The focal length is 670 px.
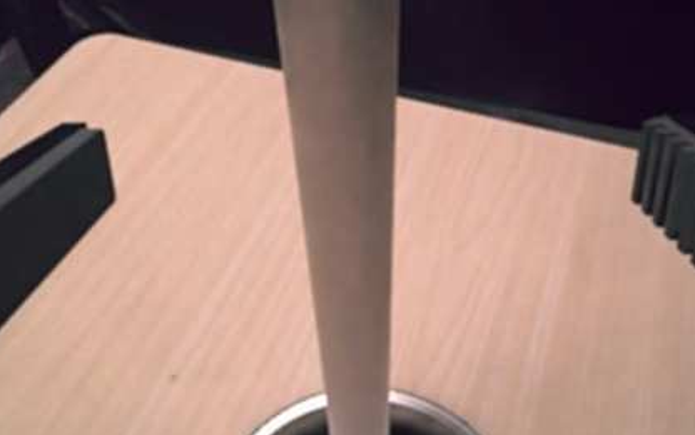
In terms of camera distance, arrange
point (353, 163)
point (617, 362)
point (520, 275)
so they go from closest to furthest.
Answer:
point (353, 163) < point (617, 362) < point (520, 275)

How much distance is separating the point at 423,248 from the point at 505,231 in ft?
0.174

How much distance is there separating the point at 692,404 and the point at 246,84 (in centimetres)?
36.8

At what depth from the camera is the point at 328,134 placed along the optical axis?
0.110m

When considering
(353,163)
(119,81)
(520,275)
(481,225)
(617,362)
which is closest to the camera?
(353,163)

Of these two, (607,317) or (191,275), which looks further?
(191,275)

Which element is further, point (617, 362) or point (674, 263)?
point (674, 263)

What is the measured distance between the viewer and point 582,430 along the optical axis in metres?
0.330

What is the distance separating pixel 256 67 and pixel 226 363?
0.853ft

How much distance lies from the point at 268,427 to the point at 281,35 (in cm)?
26.7

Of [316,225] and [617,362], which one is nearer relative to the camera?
[316,225]

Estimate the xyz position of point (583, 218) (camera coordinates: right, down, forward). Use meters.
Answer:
(0.149, 0.000, 0.420)

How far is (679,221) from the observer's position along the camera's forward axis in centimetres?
8.4

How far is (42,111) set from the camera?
1.649ft

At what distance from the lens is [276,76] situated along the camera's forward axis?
1.716ft

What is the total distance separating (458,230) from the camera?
41.6cm

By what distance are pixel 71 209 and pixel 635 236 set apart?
0.387 m

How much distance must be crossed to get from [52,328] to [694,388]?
347mm

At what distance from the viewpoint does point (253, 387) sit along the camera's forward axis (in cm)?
35.0

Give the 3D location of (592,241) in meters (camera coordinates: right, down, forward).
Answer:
(0.150, 0.015, 0.407)

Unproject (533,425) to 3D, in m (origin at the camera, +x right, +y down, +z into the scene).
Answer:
(0.093, 0.104, 0.332)

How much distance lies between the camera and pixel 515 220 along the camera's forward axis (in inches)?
16.56

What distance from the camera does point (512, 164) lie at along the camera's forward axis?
45.3cm
